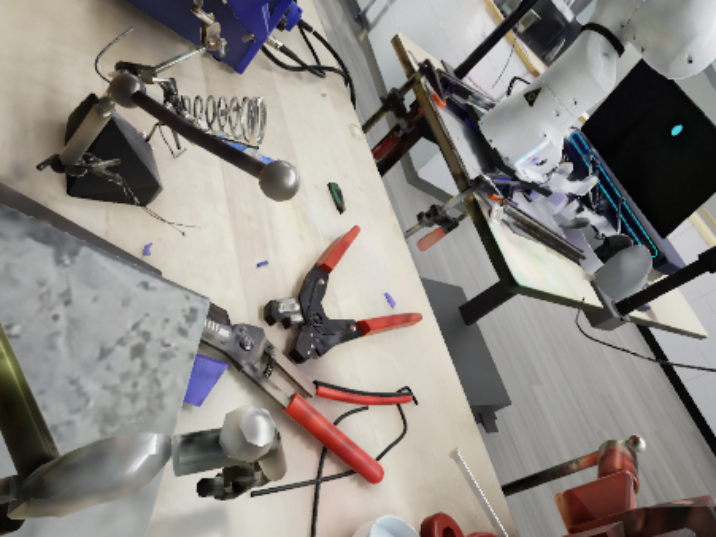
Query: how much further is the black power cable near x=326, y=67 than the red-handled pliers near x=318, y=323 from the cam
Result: about 10.2 inches
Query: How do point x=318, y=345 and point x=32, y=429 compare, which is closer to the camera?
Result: point x=32, y=429
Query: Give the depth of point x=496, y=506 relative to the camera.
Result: about 16.3 inches
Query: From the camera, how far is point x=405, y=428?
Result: about 15.3 inches
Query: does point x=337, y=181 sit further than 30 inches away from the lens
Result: no
